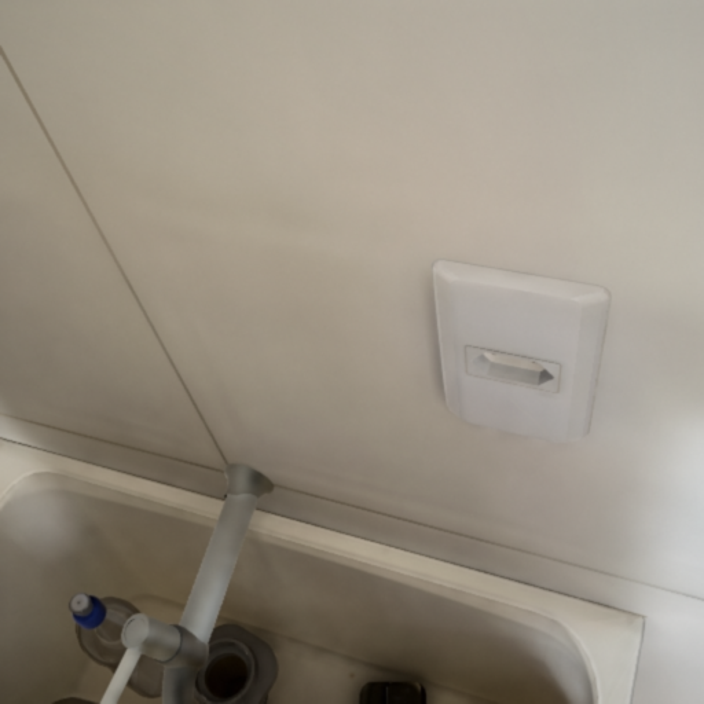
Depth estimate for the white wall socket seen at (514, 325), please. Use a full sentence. The camera depth at the white wall socket seen at (514, 325) is 0.349 m.
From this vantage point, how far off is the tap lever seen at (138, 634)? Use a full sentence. The tap lever seen at (138, 634) is at a depth of 0.507 m.
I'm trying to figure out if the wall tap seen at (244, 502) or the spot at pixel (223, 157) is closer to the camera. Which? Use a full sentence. Checking the wall tap seen at (244, 502) against the spot at pixel (223, 157), the one with less depth is the spot at pixel (223, 157).
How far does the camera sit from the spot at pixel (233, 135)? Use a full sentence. The spot at pixel (233, 135) is at a depth of 0.327 m.
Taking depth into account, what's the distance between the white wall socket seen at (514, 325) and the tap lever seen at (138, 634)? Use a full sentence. The straight-line distance between the white wall socket seen at (514, 325) and the tap lever seen at (138, 634) is 0.311 m.
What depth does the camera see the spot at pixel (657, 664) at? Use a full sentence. From the lens, the spot at pixel (657, 664) is about 0.642 m away.
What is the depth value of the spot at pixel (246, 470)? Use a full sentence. The distance from the camera to the spot at pixel (246, 470) is 0.602 m.
